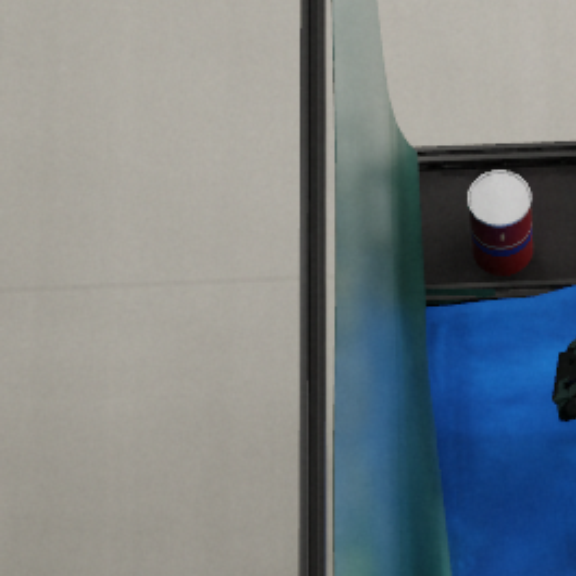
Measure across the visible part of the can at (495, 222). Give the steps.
Actual size ≈ 6.5 cm
Edge pixels: (469, 222), (532, 222)
Size in the image = 532 − 469 = 63 px
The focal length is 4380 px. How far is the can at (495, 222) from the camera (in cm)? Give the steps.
Depth = focal length × actual size / size in the image = 4380 × 6.5 / 63 = 451.9 cm
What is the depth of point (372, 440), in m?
3.977
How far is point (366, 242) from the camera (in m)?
4.013
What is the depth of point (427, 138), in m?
5.552
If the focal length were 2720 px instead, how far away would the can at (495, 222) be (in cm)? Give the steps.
Depth = focal length × actual size / size in the image = 2720 × 6.5 / 63 = 280.6 cm
